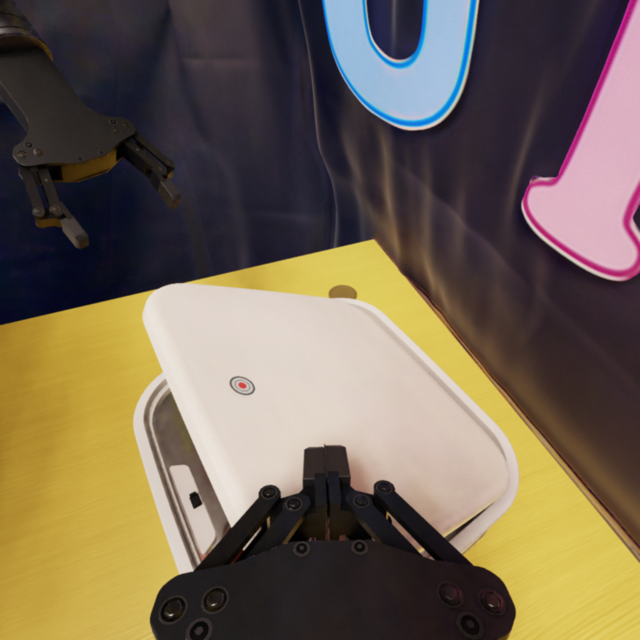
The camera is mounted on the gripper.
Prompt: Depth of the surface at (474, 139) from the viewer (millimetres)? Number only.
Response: 431

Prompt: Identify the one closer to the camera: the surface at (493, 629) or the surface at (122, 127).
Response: surface at (493, 629)

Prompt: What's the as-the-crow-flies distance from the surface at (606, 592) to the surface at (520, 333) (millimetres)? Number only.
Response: 310

